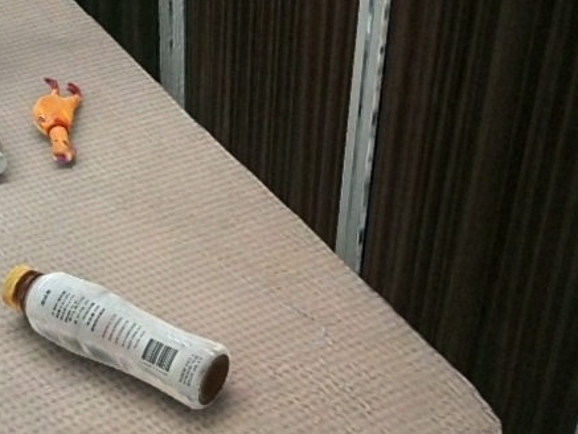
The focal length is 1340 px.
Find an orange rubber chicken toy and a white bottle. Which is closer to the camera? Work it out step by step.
Orange rubber chicken toy: pixel (61, 110), depth ≈ 147.9 cm
White bottle: pixel (117, 336), depth ≈ 115.9 cm
Compare the depths: 115.9 < 147.9
Closer to the camera: white bottle
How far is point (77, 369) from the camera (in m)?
1.196
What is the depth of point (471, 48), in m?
1.457
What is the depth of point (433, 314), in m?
1.682
